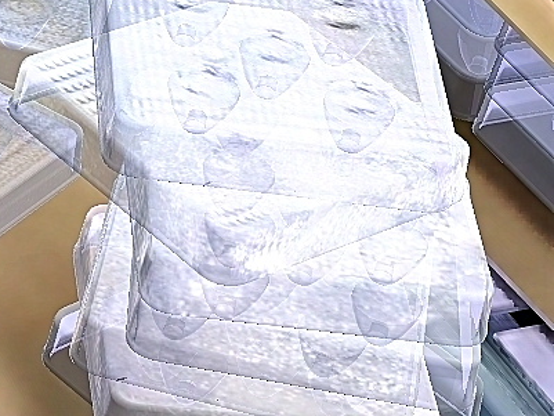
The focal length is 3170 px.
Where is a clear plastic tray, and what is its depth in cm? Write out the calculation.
Position in the image: (434, 304)
Endpoints: (142, 299), (486, 261)
Size in pixels = √((486 − 142)² + (299 − 261)²) = 346 px
Real size ≈ 10.3 cm
Distance = focal length × real size / size in pixels = 3170 × 10.3 / 346 = 94.4 cm
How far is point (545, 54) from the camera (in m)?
1.06
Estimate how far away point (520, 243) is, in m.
1.08
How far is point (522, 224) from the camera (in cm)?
109.2
